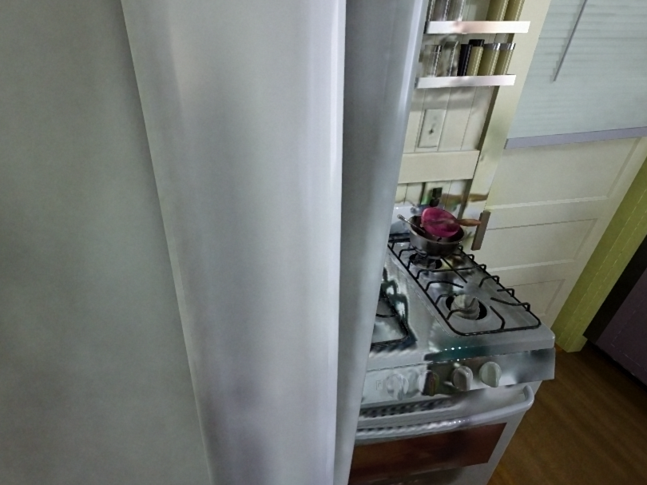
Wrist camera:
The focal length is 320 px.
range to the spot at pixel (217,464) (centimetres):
6.1
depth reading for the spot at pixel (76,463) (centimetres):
12.3
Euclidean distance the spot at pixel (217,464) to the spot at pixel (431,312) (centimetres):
88.3
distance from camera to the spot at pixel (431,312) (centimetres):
88.1
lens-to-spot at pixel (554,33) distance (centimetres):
113.0
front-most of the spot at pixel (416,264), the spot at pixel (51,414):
spot at pixel (51,414)
